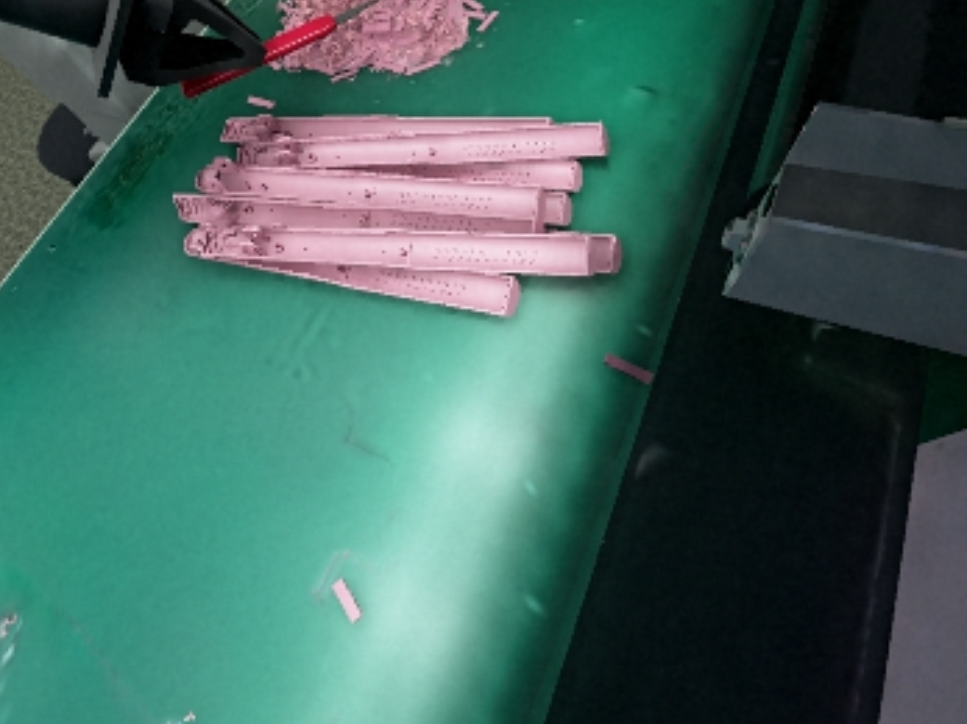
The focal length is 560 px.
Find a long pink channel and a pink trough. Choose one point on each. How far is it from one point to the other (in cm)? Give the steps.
Long pink channel: at (511, 146), depth ≈ 42.8 cm
Pink trough: at (333, 182), depth ≈ 43.3 cm
Gap across the image ≈ 14.1 cm
Depth gap = 43.3 - 42.8 = 0.5 cm
Total distance = √(gap across the image² + depth gap²) = √(14.1² + 0.5²) = 14.1 cm
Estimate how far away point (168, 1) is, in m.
0.311
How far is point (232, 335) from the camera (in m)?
0.417
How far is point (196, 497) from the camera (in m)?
0.366
